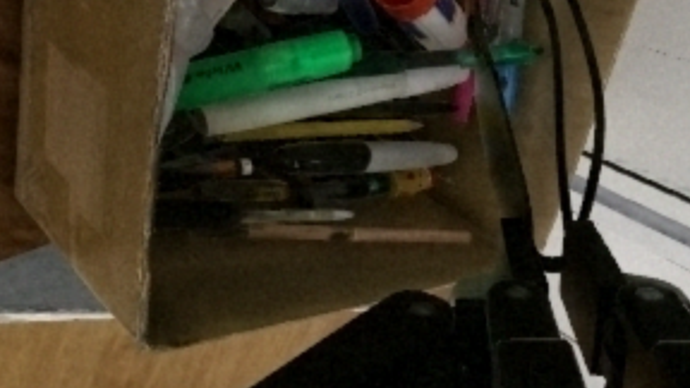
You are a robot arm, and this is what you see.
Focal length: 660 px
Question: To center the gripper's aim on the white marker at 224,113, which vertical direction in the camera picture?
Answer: Up

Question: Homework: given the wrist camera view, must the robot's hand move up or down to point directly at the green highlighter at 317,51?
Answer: Up

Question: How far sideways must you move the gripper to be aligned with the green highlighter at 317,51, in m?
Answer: Left by 0.08 meters

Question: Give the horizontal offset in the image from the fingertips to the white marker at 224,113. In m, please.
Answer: Left by 0.11 meters

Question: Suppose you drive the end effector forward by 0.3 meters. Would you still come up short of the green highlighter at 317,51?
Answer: No

